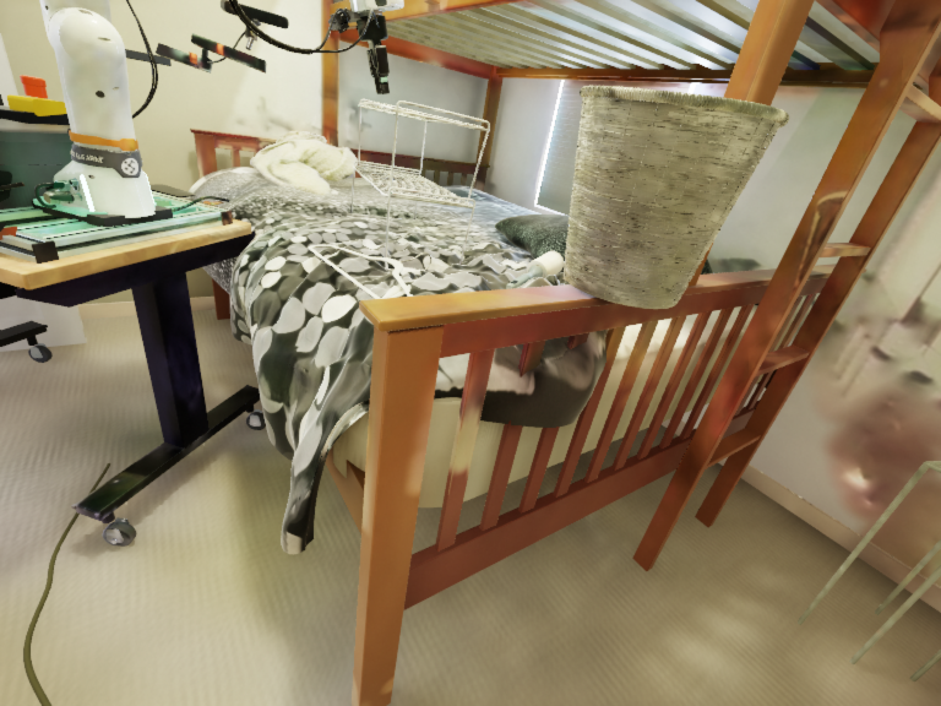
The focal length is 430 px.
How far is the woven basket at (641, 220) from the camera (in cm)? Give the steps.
Real span ≈ 28.2 cm
Edges: (665, 308), (685, 93)
Apparent span = √((685 - 665)² + (308 - 93)²) = 216 px
Depth = focal length · real span / apparent span = 430 · 28.2 / 216 = 56.1 cm
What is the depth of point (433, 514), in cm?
140.3
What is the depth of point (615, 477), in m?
1.063
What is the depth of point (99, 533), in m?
1.169
